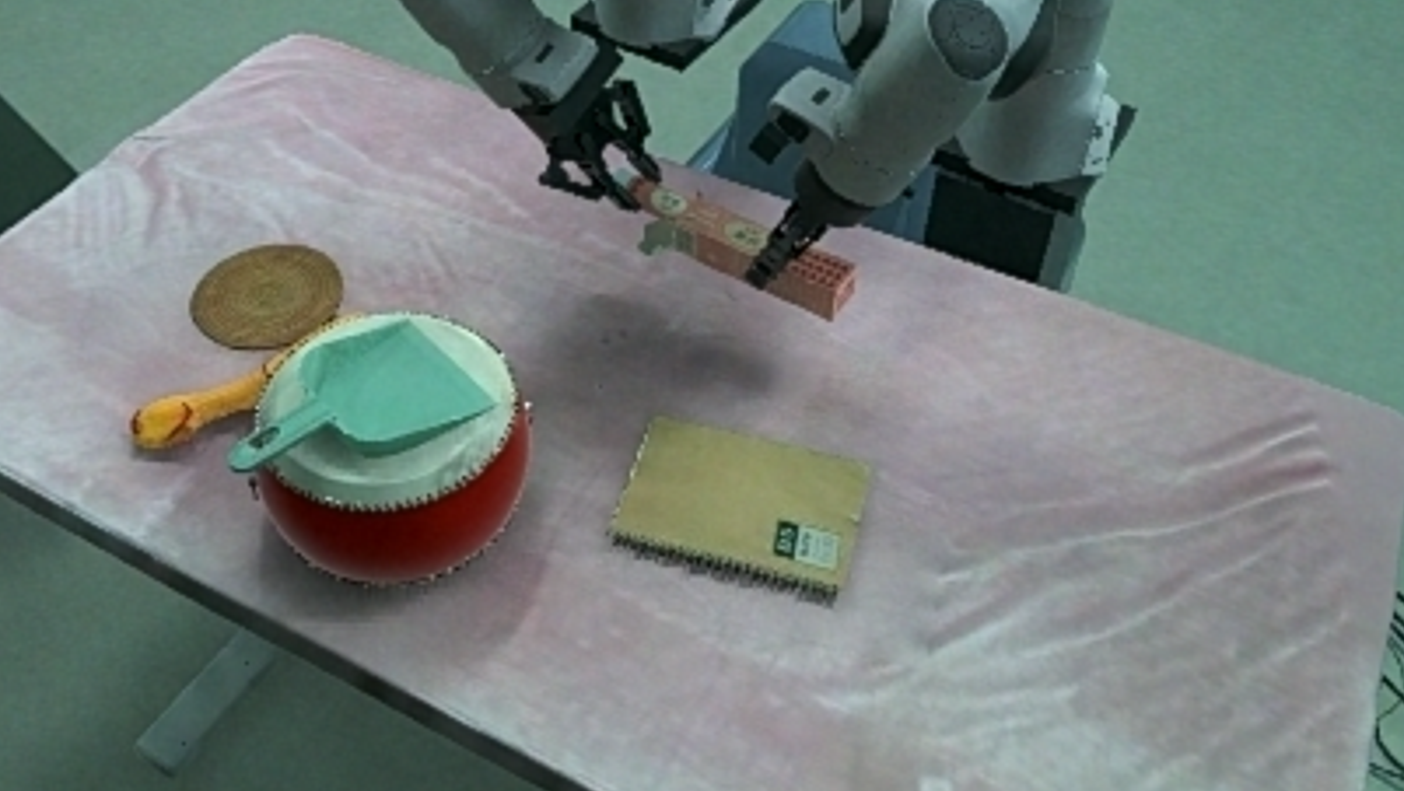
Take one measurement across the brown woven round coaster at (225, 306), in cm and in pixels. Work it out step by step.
Physical size: about 15.3 cm
Edges: (192, 297), (343, 297)
Apparent size = 343 - 192 = 151 px
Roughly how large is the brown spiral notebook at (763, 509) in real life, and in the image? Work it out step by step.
Physical size: about 19.6 cm
Edges: (630, 476), (854, 532)
Apparent size = sqrt((854 - 630)^2 + (532 - 476)^2) = 231 px
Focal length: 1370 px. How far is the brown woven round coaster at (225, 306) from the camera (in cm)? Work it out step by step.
Distance = focal length * physical size / apparent size = 1370 * 15.3 / 151 = 138.8 cm
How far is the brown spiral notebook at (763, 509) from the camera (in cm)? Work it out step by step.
Distance = focal length * physical size / apparent size = 1370 * 19.6 / 231 = 116.2 cm
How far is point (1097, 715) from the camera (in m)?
1.039
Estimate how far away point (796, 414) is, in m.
1.273
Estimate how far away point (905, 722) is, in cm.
103.6
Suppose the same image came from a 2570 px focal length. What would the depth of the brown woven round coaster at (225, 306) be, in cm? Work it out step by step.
Distance = focal length * physical size / apparent size = 2570 * 15.3 / 151 = 260.4 cm
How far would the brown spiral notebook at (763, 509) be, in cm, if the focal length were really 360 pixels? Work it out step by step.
Distance = focal length * physical size / apparent size = 360 * 19.6 / 231 = 30.5 cm
